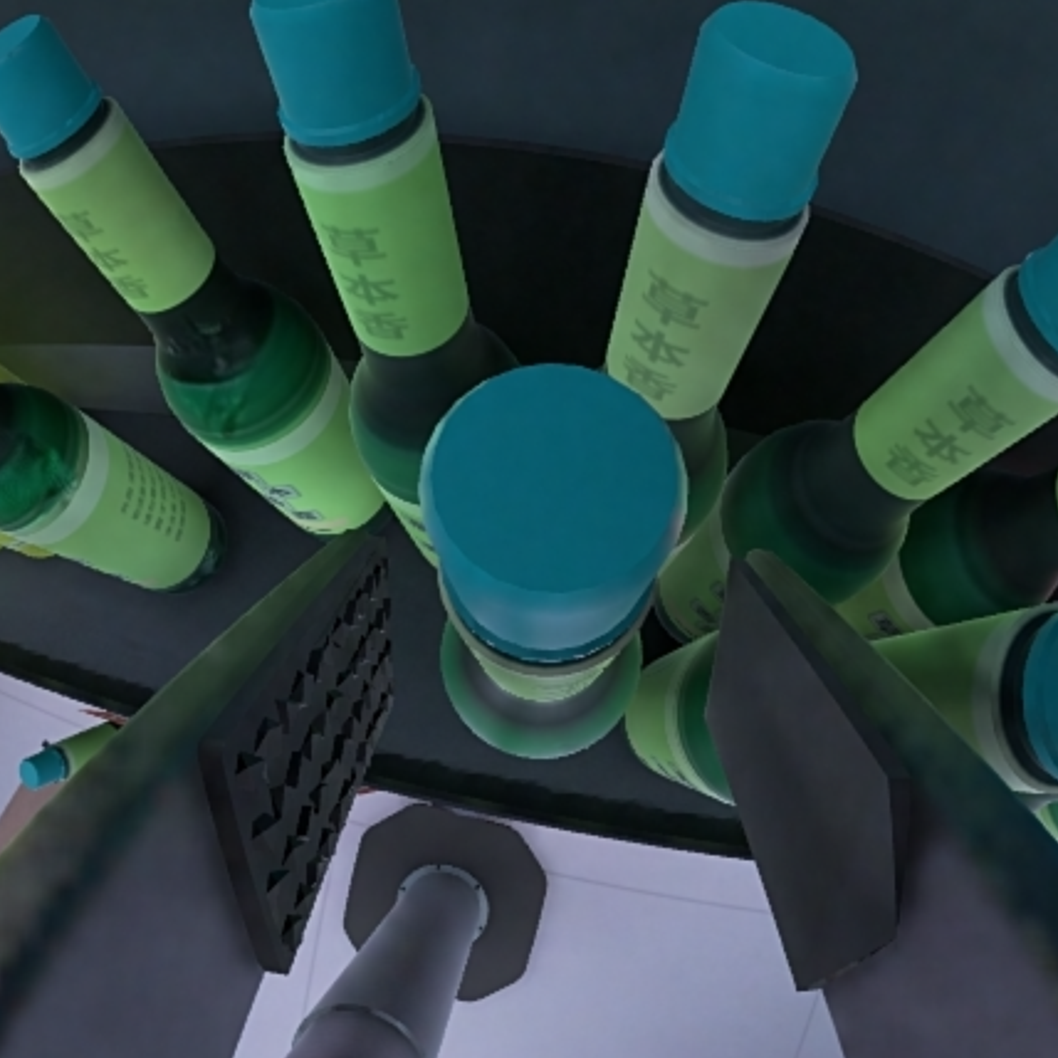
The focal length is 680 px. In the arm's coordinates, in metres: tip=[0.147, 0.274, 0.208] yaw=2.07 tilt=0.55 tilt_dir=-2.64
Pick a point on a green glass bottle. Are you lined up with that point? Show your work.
Green glass bottle: pixel (241, 362)
Where the gripper would land: (542, 690)
Offset right in the image ≈ -0.079 m
Offset up in the image ≈ 0.070 m
Image right, in the arm's axes = (cos(yaw), sin(yaw)) = (cos(2.07), sin(2.07)) = (-0.479, 0.878)
Image up, in the arm's axes = (-sin(yaw), cos(yaw)) = (-0.878, -0.479)
Move = offset right × image right + offset up × image up = -0.079 × (-0.479, 0.878) + 0.070 × (-0.878, -0.479) = (-0.024, -0.103) m
Goal = tip + move = (0.147, 0.274) + (-0.024, -0.103) = (0.123, 0.171) m
Length of the move = √((-0.024)² + (-0.103)²) = 0.106 m
Lined up (within 0.02 m)? 0.106 ≥ 0.02, so no
